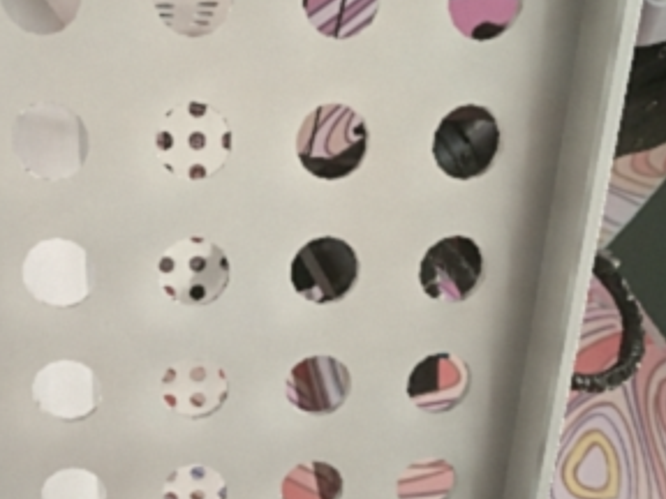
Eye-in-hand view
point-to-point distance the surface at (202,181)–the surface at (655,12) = 10.0 inches
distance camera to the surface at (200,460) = 2.5 inches
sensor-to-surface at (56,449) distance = 2.3 inches
